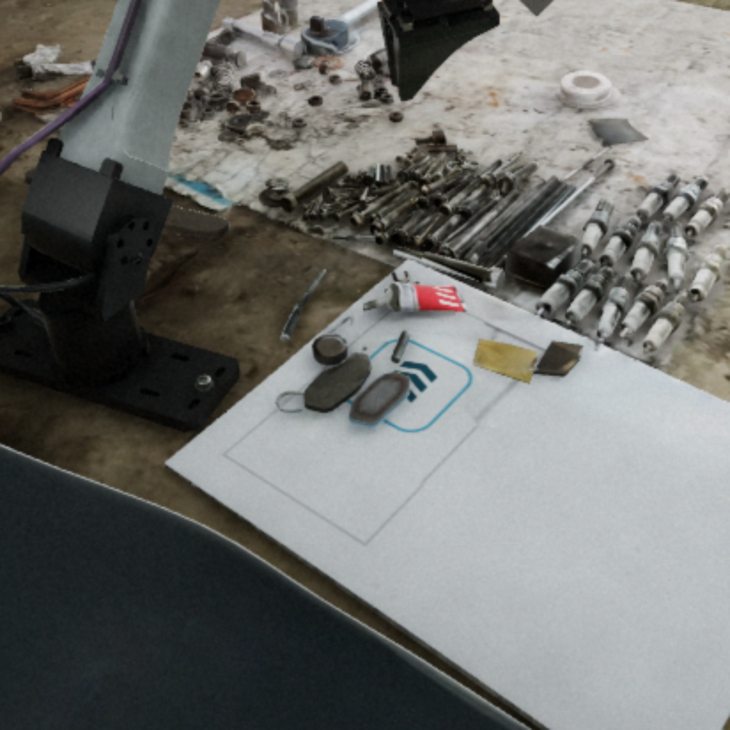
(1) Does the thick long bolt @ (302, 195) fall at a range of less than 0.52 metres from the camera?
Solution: No.
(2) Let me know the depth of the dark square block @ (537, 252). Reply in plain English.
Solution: Depth: 0.781 metres.
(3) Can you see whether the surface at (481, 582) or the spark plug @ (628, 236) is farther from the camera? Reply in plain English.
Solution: The spark plug @ (628, 236) is further away.
